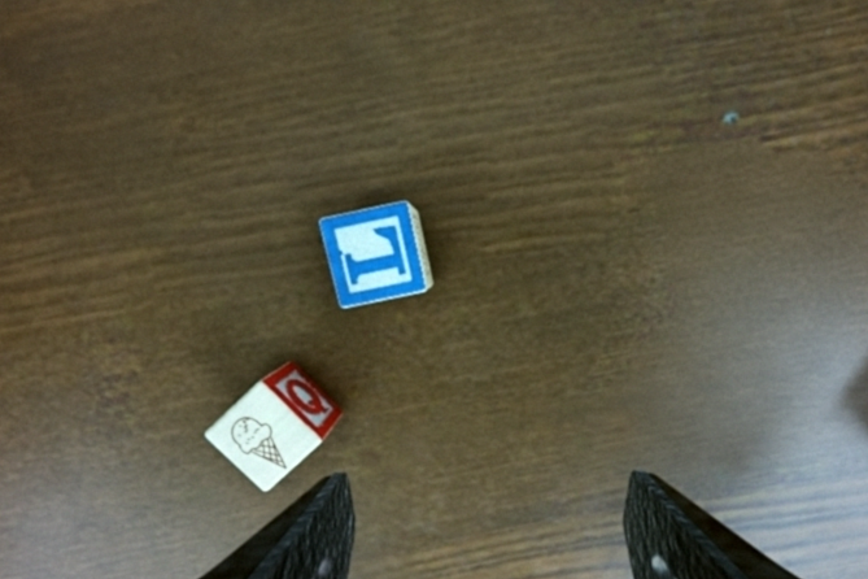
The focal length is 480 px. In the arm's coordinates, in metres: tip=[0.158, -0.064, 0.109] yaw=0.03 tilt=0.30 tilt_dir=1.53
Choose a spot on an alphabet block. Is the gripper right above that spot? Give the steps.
Alphabet block: pixel (361, 262)
Spot straight below the gripper: (477, 372)
Error right in the image ≈ -0.039 m
Error up in the image ≈ 0.045 m
Image right, in the arm's axes = (cos(yaw), sin(yaw)) = (cos(0.03), sin(0.03)) = (1.000, 0.030)
Image up, in the arm's axes = (-sin(yaw), cos(yaw)) = (-0.030, 1.000)
Move = error right × image right + error up × image up = -0.039 × (1.000, 0.030) + 0.045 × (-0.030, 1.000) = (-0.040, 0.044) m
New position = tip + move = (0.158, -0.064) + (-0.040, 0.044) = (0.118, -0.020) m
Distance to move = √((-0.040)² + 0.044²) = 0.059 m
Lined up (within 0.02 m)? 0.059 ≥ 0.02, so no
